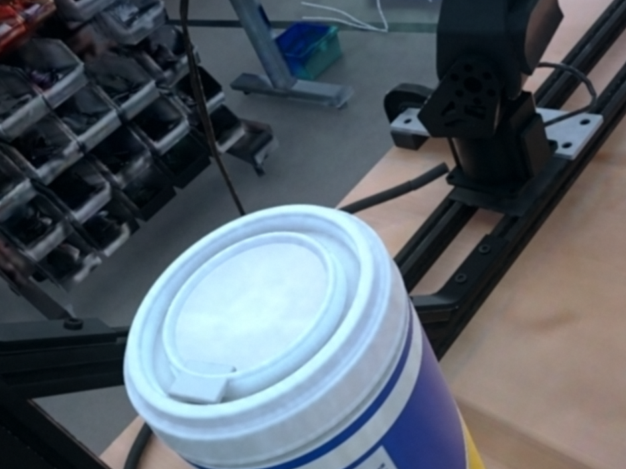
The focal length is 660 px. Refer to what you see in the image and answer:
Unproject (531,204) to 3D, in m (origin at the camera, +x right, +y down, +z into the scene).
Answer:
(0.162, -0.022, 0.495)

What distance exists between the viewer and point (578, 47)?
619 millimetres

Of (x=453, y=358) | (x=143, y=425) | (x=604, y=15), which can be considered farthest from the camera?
(x=604, y=15)

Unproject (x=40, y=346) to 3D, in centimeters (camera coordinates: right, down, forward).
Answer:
(-10.5, 4.3, 25.4)

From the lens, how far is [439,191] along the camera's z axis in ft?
1.91

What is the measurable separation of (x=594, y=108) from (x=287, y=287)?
0.40 metres

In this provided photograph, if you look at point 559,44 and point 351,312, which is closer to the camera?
point 351,312

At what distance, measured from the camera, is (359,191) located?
24.73 inches

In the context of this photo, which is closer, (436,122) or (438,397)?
(438,397)

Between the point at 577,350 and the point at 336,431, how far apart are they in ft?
0.84

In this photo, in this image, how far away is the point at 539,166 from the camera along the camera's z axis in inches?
19.06

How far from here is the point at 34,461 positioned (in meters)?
0.27

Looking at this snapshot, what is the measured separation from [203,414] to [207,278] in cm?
7.1

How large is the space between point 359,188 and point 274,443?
43.7 centimetres

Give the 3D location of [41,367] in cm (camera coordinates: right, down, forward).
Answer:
(-10.5, 5.2, 25.7)

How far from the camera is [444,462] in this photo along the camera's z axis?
26.9 centimetres

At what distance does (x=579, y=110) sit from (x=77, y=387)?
0.41 meters

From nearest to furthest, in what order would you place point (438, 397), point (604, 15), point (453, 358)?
point (438, 397) → point (453, 358) → point (604, 15)

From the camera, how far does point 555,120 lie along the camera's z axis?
0.50 m

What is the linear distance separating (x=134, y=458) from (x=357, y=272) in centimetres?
32.2

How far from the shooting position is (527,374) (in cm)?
42.0

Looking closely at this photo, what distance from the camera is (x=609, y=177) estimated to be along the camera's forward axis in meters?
0.51

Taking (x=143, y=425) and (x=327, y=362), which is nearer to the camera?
(x=327, y=362)
